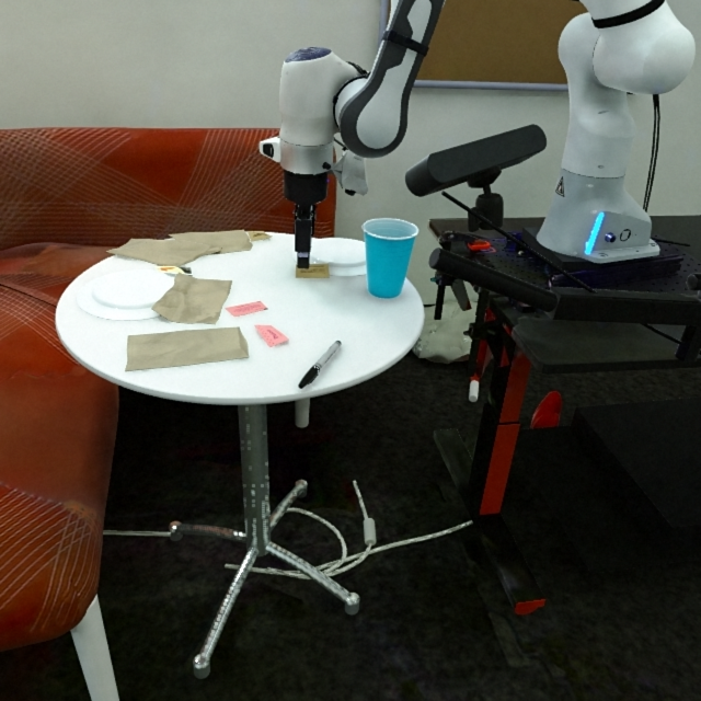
Query: I'm checking: the blue cup seen at column 390, row 244 further than 2000 mm from the camera? (Y/N)
Result: N
Query: Find the distance between the brown napkin seen at column 203, row 307 and the camera.
Result: around 1058 mm
Query: If you measured from the camera, would the white plate seen at column 95, row 299 or the surface at column 266, row 559 be closer?
Result: the white plate seen at column 95, row 299
